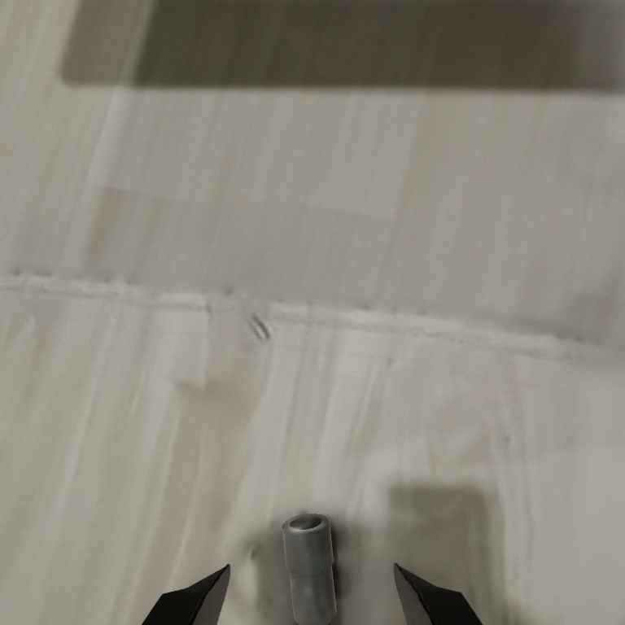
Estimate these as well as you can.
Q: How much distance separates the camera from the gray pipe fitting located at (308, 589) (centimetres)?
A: Roughly 18.7 centimetres from the viewpoint.
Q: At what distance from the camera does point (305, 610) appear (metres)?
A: Around 0.187 metres.
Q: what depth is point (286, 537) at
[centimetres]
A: It's about 19.3 centimetres away.
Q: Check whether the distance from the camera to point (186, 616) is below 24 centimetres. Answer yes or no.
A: Yes.
